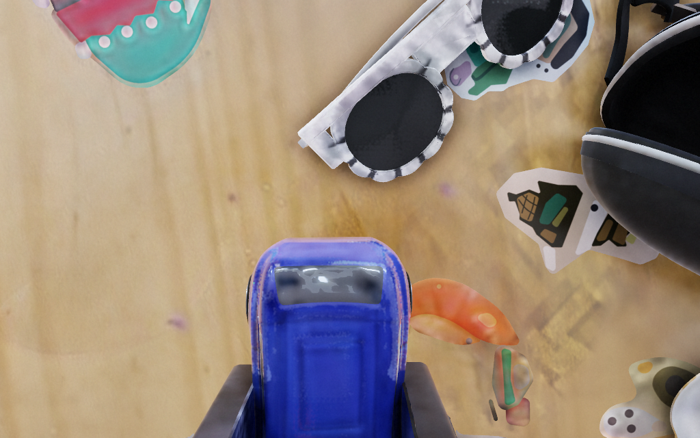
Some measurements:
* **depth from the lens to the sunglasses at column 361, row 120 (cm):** 18.5
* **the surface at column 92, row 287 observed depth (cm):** 21.0
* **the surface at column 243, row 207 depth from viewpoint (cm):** 20.6
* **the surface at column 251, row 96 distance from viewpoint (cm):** 20.3
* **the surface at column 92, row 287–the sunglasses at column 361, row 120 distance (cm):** 12.9
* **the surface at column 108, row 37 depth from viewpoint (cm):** 20.2
